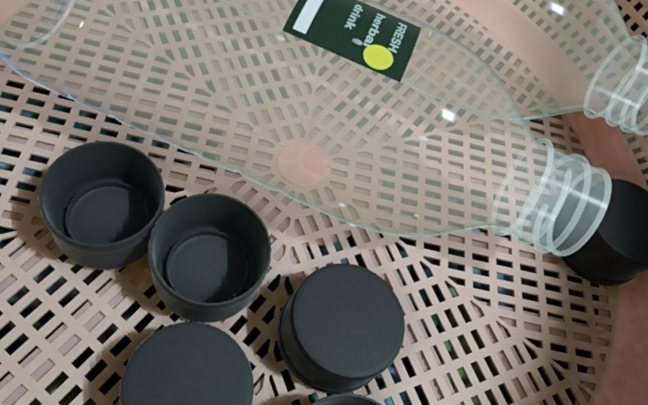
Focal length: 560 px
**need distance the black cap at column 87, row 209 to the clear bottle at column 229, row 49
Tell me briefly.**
Just about 6.9 centimeters.

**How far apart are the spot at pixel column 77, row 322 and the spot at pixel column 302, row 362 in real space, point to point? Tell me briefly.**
About 6.3 centimeters apart.

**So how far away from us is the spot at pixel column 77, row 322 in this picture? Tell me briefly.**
That's 15.1 centimeters.

